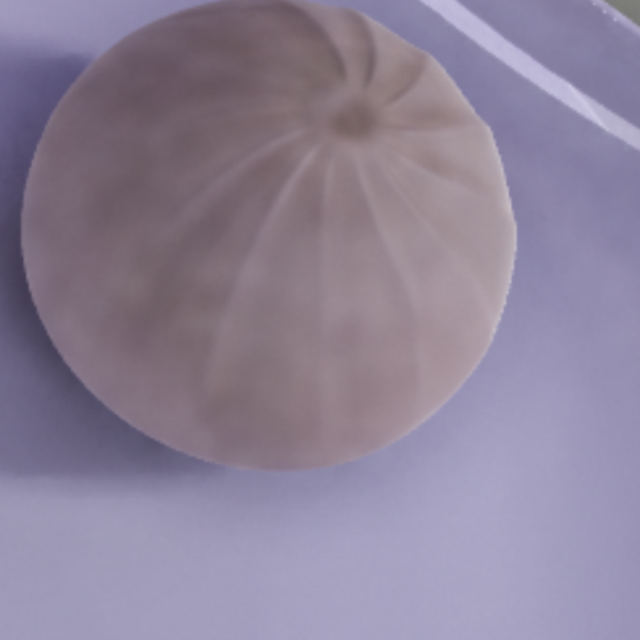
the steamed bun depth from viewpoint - 17.0 cm
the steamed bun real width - 4.9 cm
